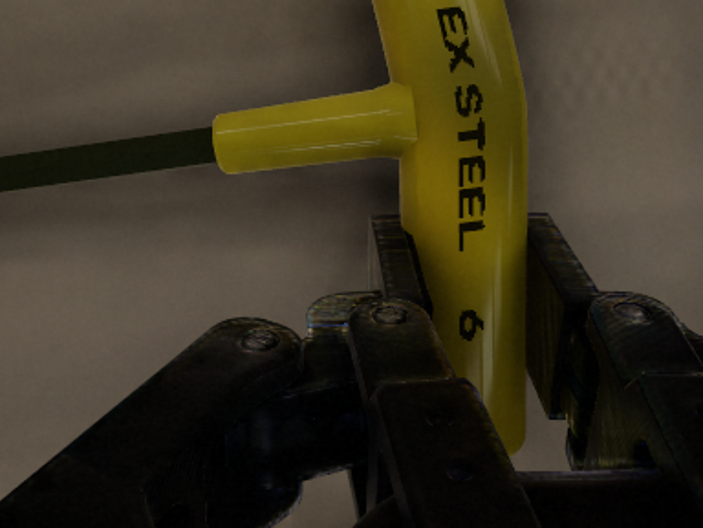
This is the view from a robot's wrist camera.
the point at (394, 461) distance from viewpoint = 9.3 centimetres.
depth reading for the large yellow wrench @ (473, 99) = 15.2 centimetres.
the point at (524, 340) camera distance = 15.8 centimetres.
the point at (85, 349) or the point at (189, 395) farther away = The point at (85, 349).
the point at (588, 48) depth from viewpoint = 18.2 centimetres.
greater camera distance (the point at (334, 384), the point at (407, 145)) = The point at (407, 145).
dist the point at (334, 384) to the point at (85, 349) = 8.8 centimetres.
